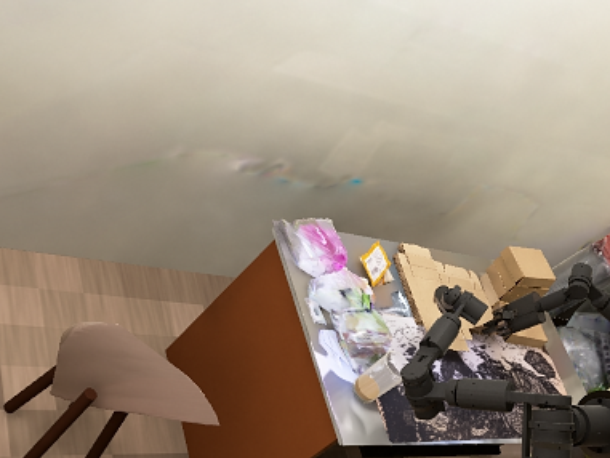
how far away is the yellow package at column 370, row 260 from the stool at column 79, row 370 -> Around 0.92 meters
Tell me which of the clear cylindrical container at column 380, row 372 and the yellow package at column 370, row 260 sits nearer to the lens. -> The clear cylindrical container
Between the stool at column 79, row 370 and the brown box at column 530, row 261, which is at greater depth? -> The brown box
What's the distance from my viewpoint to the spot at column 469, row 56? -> Around 2.77 meters
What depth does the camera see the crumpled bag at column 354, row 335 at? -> Around 2.47 meters
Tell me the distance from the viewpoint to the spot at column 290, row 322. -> Around 2.55 meters
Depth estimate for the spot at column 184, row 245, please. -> Around 3.19 meters
